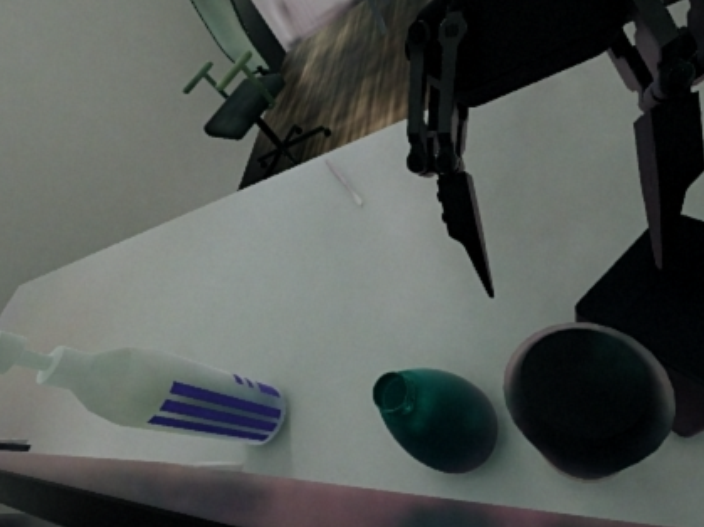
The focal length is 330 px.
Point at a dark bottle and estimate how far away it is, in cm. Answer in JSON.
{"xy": [610, 422], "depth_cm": 9.7}
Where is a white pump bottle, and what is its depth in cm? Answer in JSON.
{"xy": [210, 403], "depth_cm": 32.3}
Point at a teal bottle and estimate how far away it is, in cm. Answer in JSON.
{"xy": [452, 413], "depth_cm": 22.2}
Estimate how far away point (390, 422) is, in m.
0.211
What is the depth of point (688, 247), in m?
0.208
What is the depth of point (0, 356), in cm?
22.0
